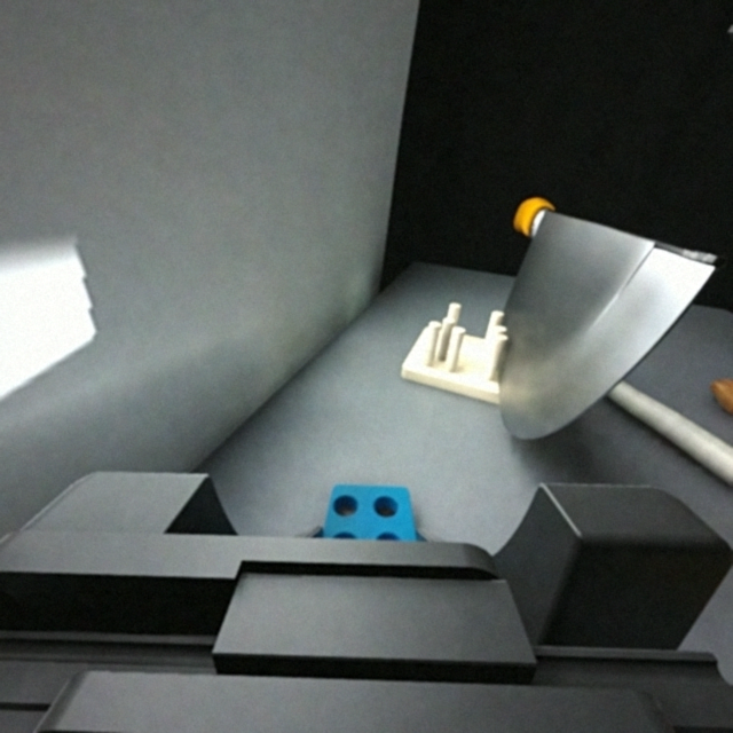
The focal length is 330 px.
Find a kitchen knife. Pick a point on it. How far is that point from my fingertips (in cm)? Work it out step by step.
Where the fingertips would meet: pixel (366, 535), depth ~ 15.0 cm
Kitchen knife: pixel (580, 331), depth ~ 13.6 cm
Forward = object depth - fingertip depth = 13.6 - 15.0 = -1.4 cm
Right of the fingertips ~ 8.7 cm
Down from the fingertips ~ -9.0 cm
Distance = sqrt(forward**2 + right**2 + down**2) = sqrt((-1.4)**2 + 8.7**2 + (-9.0)**2) = 12.6 cm
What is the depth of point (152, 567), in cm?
3.6
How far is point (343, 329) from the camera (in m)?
0.376
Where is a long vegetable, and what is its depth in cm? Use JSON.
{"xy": [710, 455], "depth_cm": 21.4}
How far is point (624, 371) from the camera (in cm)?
10.2
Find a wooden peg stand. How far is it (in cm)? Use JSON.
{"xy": [441, 364], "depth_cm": 29.8}
